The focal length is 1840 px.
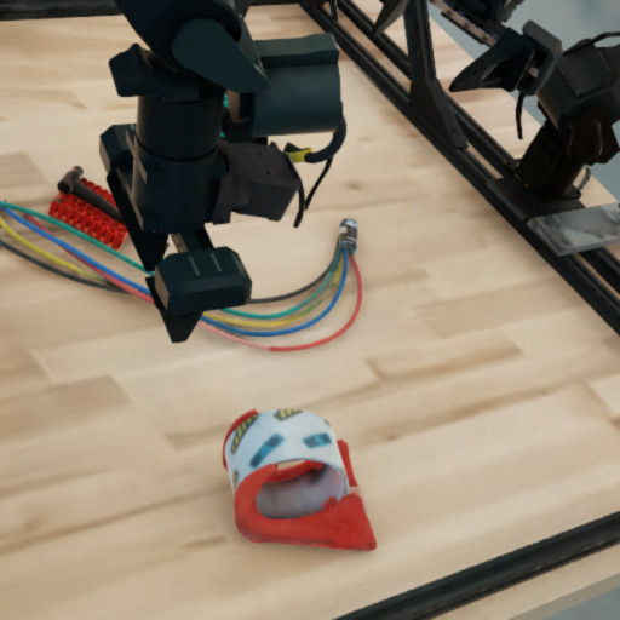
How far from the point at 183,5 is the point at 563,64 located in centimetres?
73.7

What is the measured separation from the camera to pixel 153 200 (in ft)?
4.094

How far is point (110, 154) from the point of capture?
131.4cm

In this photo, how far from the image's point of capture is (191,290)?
1.217 meters

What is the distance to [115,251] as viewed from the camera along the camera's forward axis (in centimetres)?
155.1

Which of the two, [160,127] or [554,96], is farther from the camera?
[554,96]

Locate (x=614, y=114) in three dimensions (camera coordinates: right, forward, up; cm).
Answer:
(29.7, 179.3, 19.1)

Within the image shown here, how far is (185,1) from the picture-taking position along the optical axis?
3.717 ft

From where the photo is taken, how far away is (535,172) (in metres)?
1.835

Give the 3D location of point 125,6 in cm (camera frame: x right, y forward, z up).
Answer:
(-11.4, 113.5, 18.7)

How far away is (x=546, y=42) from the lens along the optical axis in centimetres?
156.5

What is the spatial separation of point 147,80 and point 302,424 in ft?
0.988

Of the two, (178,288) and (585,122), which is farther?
(585,122)

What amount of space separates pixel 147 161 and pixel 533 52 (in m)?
0.464

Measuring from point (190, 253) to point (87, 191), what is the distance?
0.354m

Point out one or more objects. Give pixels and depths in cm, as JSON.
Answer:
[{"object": "tape roll", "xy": [339, 507], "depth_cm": 136.4}, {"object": "red block", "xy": [96, 224], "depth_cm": 155.9}]

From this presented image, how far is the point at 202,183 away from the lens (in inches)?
48.96
